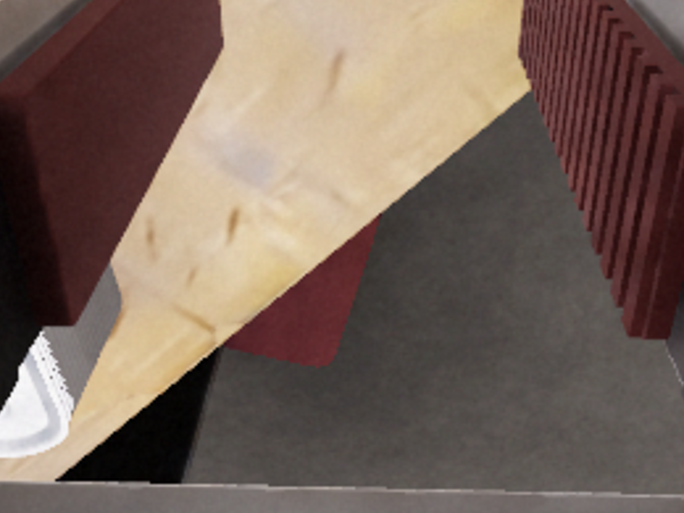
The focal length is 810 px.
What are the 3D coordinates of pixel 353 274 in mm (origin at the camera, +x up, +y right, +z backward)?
(-23, 17, -1107)

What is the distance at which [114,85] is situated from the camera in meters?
0.076

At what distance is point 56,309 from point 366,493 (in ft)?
0.156

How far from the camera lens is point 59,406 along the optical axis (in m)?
0.207

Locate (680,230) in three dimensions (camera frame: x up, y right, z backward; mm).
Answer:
(2, 26, -60)

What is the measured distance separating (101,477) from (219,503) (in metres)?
0.623

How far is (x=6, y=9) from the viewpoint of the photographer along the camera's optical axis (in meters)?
0.072

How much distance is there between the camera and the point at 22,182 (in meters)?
0.061

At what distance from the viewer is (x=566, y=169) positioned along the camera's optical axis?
91mm

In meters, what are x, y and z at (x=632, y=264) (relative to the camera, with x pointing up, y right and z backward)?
(-0.001, 0.024, -0.066)

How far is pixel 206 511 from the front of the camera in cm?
2.7

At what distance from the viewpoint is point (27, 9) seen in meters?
0.072

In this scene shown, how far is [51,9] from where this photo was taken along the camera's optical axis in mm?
72

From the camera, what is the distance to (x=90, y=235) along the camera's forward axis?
7.2cm
